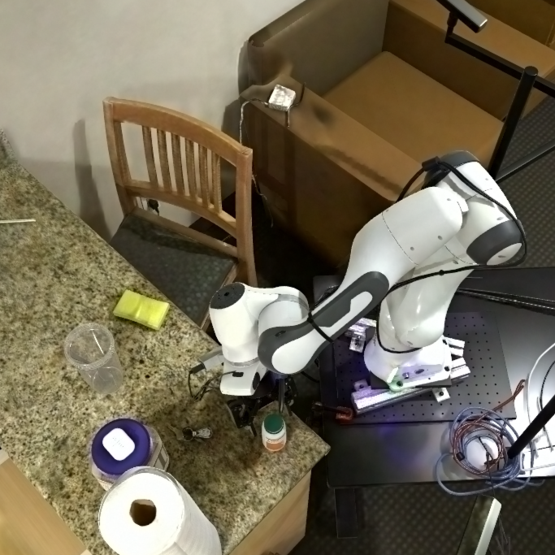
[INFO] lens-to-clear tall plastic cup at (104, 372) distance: 1.47m
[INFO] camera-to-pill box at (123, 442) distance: 1.32m
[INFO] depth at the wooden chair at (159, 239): 2.21m
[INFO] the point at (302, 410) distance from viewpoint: 2.55m
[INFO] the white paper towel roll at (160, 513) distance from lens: 1.16m
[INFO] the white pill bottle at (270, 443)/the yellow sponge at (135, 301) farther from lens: The yellow sponge
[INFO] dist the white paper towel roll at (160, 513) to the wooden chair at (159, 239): 1.18m
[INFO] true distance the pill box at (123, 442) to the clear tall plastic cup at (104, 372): 0.20m
